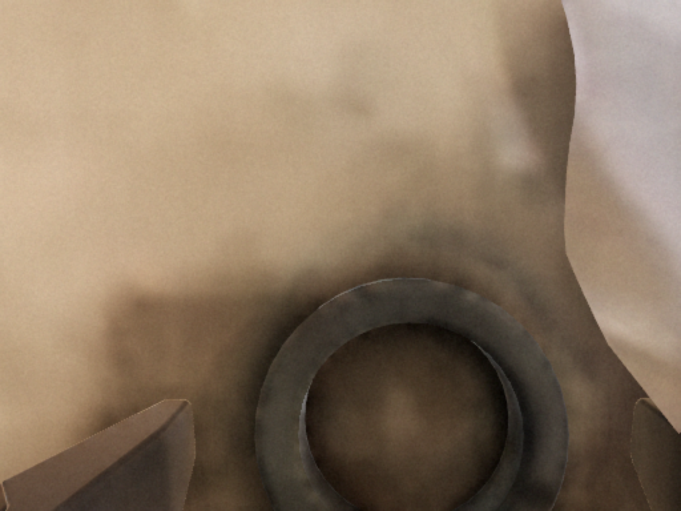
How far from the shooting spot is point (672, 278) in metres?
0.077

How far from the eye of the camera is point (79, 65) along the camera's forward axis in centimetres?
12.5

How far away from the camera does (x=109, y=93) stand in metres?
0.125

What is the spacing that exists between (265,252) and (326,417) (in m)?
0.031

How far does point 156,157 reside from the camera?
125 millimetres

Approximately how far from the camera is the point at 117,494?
3.22 inches

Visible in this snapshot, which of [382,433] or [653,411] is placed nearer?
[653,411]

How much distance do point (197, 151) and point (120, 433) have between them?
2.10 inches

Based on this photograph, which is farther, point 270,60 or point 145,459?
point 270,60

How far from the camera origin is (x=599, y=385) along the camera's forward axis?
4.76 inches

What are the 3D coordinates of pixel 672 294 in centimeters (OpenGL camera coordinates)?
(3.7, -0.4, -7.8)

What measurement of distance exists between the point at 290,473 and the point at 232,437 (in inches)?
0.74

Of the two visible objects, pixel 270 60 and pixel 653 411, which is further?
pixel 270 60

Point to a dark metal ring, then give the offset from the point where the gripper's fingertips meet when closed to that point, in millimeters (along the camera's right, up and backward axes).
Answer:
[363, 309], offset (-7, 20, 1)

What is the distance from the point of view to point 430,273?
122mm

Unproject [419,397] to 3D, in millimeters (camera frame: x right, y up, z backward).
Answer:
(14, -25, -122)

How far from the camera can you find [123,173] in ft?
0.409

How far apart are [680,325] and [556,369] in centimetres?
4.4
